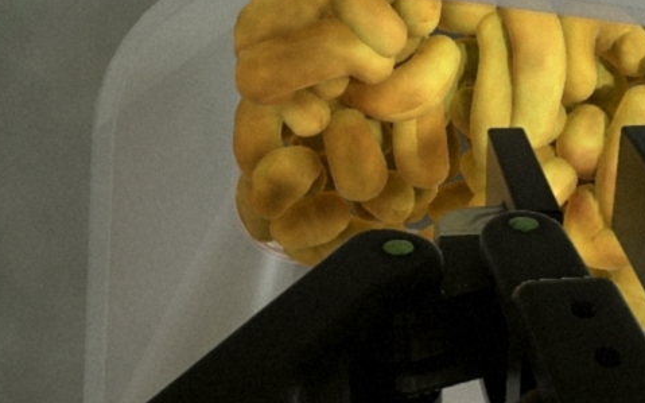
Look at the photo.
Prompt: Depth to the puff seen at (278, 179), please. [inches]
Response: approx. 9.2 in

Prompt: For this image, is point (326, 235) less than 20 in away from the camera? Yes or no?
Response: yes

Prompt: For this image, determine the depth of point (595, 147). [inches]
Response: approx. 9.1 in

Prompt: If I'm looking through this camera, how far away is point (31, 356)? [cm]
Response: approx. 30.1 cm

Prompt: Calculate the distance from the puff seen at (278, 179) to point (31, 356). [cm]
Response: approx. 12.1 cm

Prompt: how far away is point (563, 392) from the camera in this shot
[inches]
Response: approx. 3.3 in

